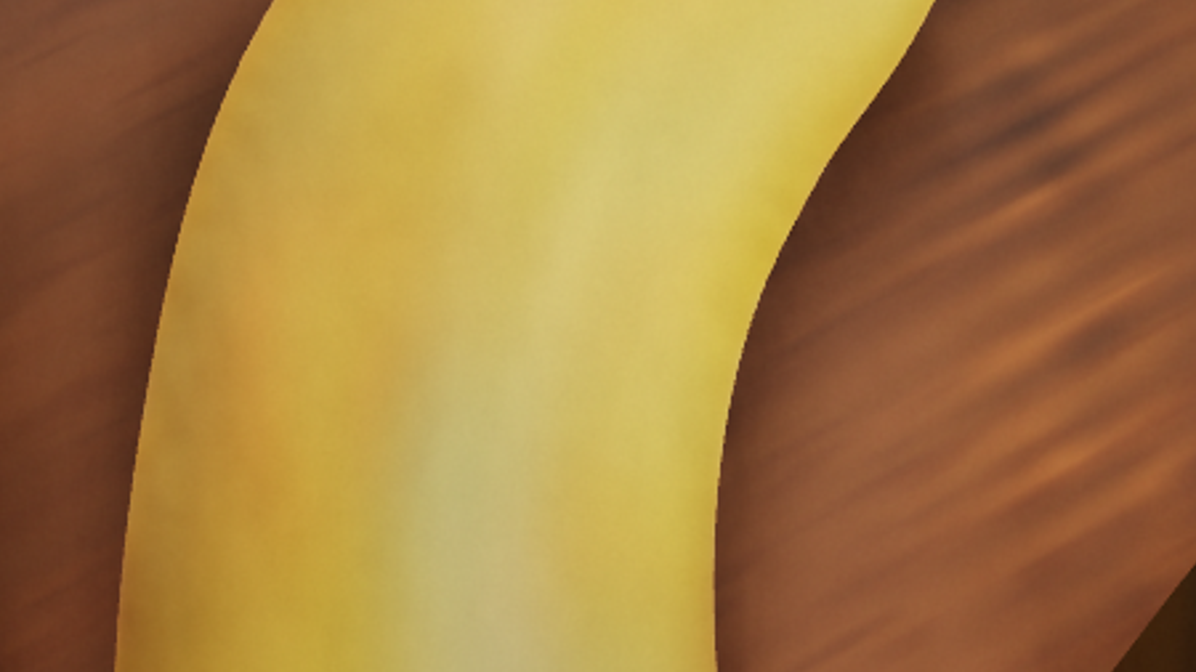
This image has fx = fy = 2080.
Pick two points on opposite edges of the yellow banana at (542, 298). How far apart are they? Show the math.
Physical span ≈ 2.8 cm
Edge pixels: (186, 212), (741, 347)
Apparent span = √((741 - 186)² + (347 - 212)²) = 571 px
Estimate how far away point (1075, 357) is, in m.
0.12
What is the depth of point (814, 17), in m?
0.10
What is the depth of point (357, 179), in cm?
9.5
